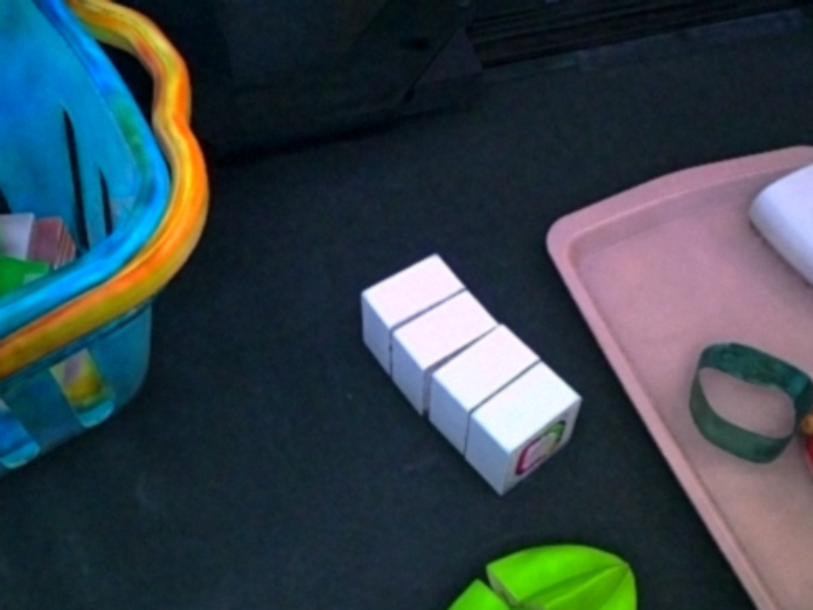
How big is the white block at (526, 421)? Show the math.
Physical size ≈ 5.2 cm
Opposite edges: (471, 466), (571, 387)
Apparent size = √((571 − 471)² + (466 − 387)²) = 127 px
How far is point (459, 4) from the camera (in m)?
0.499
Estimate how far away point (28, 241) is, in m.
0.428
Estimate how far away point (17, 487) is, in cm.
40.6
